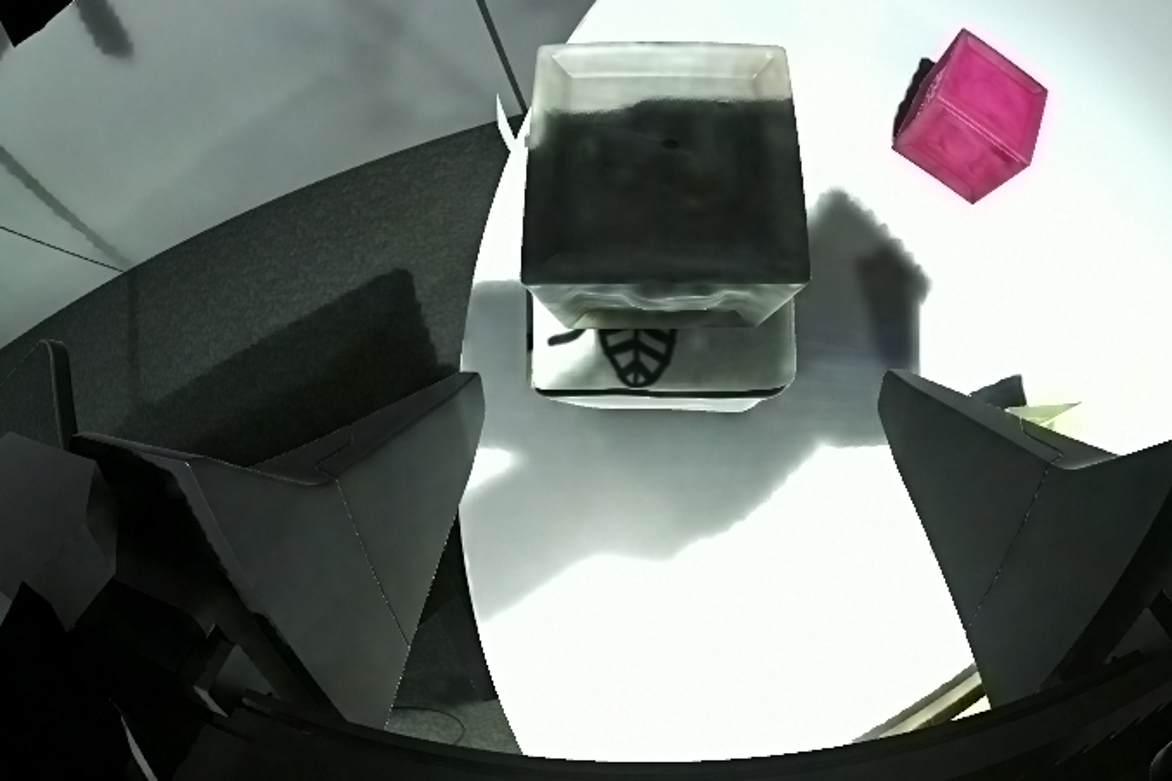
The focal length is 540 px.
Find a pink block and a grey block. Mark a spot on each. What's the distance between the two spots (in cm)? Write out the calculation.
Pink block: at (989, 129), depth: about 19.0 cm
Grey block: at (663, 160), depth: about 10.2 cm
Difference across the image: about 15.4 cm
Depth difference = 19.0 - 10.2 = 8.8 cm
Total distance = sqrt(difference across the image^2 + depth difference^2) = sqrt(15.4^2 + 8.8^2) = 17.7 cm
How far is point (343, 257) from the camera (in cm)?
101.6
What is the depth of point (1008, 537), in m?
0.07
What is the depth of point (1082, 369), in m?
0.22
